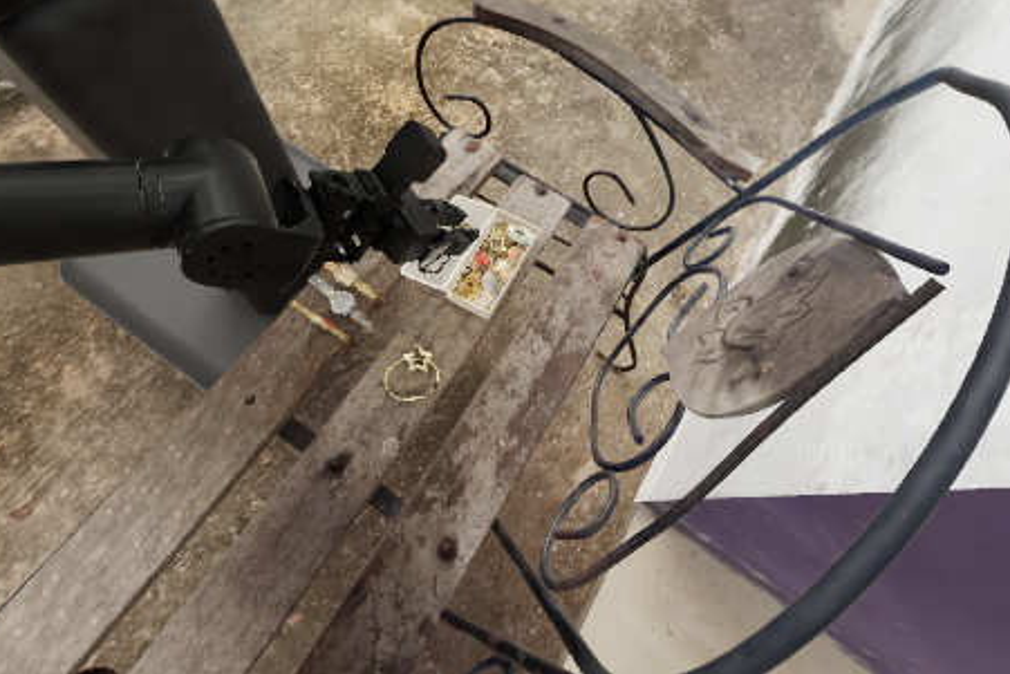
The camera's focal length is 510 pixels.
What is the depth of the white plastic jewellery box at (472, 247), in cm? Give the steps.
Real span ~ 14.3 cm
Opposite edges: (445, 293), (495, 210)
Apparent span = sqrt((495 - 445)**2 + (293 - 210)**2) = 97 px
Distance from the camera = focal length * real span / apparent span = 510 * 14.3 / 97 = 75.2 cm
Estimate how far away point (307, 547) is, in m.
0.561
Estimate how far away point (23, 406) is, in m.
1.006
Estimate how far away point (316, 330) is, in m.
0.668
